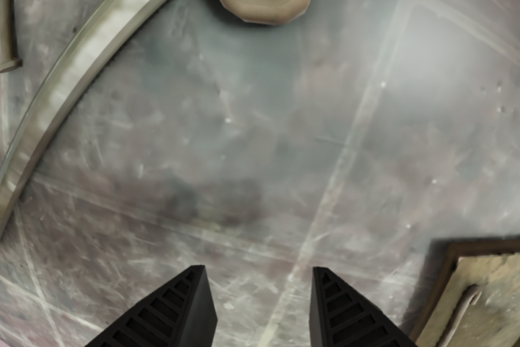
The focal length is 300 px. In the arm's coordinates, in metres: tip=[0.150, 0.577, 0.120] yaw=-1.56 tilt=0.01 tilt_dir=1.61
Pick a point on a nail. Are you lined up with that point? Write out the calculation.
Nail: pixel (7, 66)
Where the gripper would land: (271, 198)
Offset right in the picture ≈ -0.149 m
Offset up in the picture ≈ 0.088 m
Picture right, in the arm's axes = (cos(yaw), sin(yaw)) = (cos(-1.56), sin(-1.56)) = (0.011, -1.000)
Picture up, in the arm's axes = (-sin(yaw), cos(yaw)) = (1.000, 0.011)
Move = offset right * picture right + offset up * picture up = -0.149 * (0.011, -1.000) + 0.088 * (1.000, 0.011) = (0.086, 0.150) m
Target = tip + move = (0.150, 0.577) + (0.086, 0.150) = (0.236, 0.727) m
Length of the move = sqrt(0.086^2 + 0.150^2) = 0.173 m
Lined up (within 0.02 m)? 0.173 >= 0.02, so no
